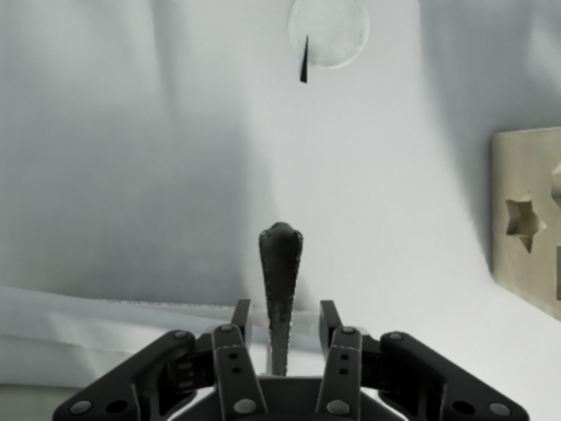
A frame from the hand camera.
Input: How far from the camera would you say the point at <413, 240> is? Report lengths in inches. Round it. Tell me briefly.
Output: About 14 inches from the camera.
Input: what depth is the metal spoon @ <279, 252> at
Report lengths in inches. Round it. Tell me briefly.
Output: Its depth is about 8 inches.
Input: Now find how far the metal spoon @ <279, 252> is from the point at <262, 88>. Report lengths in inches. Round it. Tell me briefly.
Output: Best guess: 7 inches.
